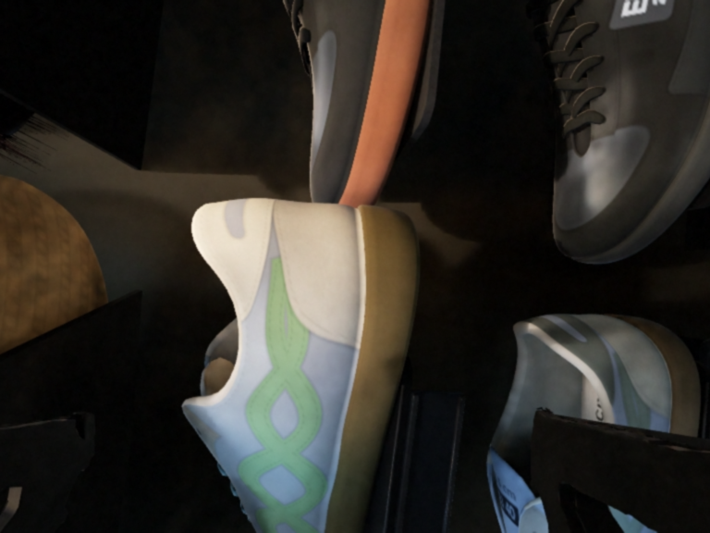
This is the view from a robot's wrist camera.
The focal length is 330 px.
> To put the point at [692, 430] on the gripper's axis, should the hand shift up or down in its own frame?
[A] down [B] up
[A]
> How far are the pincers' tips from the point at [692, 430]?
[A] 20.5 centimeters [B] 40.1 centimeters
[A]
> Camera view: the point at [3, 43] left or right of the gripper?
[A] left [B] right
[A]
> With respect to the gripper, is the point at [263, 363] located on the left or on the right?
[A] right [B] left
[B]
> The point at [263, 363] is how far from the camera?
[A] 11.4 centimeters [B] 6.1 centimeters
[A]
